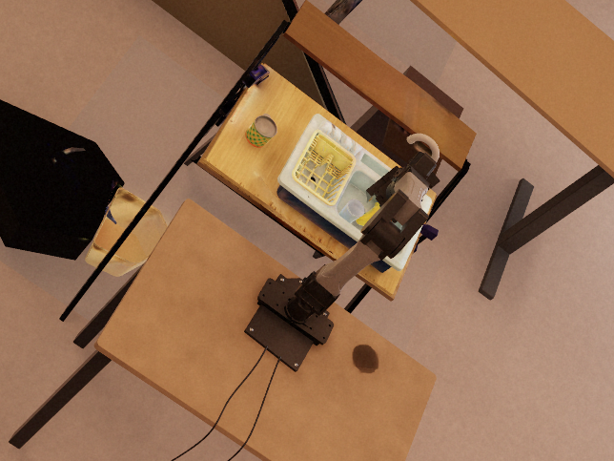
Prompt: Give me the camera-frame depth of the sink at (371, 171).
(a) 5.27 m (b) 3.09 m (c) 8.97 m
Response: b

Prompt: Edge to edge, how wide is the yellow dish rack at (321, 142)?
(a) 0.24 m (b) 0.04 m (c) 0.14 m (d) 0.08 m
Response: c

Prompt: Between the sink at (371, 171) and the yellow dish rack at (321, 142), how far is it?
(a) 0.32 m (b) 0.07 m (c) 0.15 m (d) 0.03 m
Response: c

